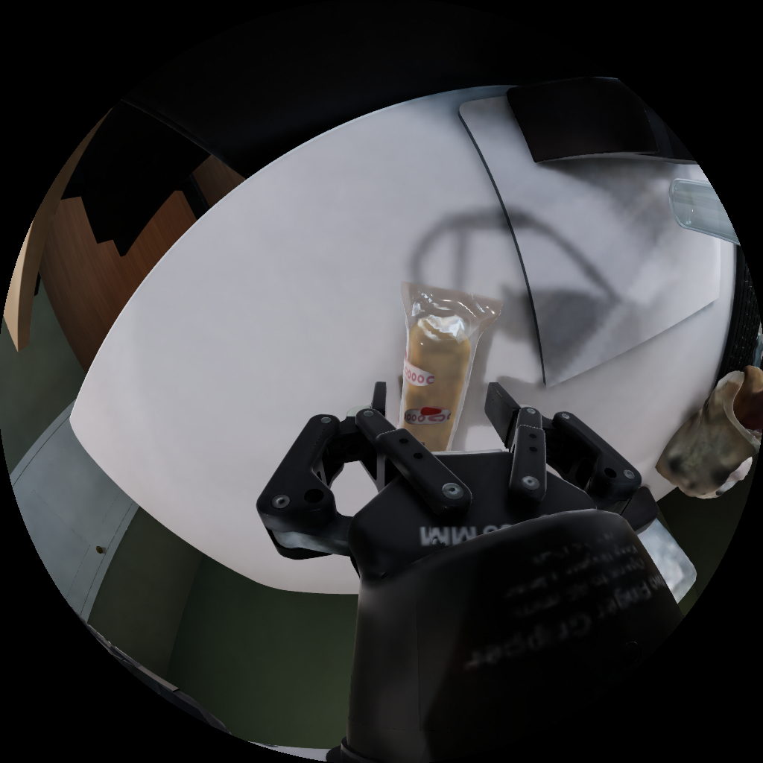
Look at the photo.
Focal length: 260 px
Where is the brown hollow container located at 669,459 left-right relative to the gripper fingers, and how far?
Close to 40.4 centimetres to the right.
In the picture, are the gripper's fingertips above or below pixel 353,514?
In the picture, the gripper's fingertips are above pixel 353,514.
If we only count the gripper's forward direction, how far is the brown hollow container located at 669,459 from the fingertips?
Around 1.7 centimetres to go.
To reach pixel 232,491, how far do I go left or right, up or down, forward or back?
That's 22.5 centimetres to the left, 16.2 centimetres down and 4.6 centimetres forward.
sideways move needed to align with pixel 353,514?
Roughly 7.0 centimetres to the left for pixel 353,514.
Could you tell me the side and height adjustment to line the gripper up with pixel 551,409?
Needs 10.9 centimetres to the right and 2.4 centimetres down to point at pixel 551,409.
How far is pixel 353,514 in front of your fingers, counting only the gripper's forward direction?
Estimated 5.1 centimetres.
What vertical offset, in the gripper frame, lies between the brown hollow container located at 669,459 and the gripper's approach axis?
Offset is 12.1 centimetres down.
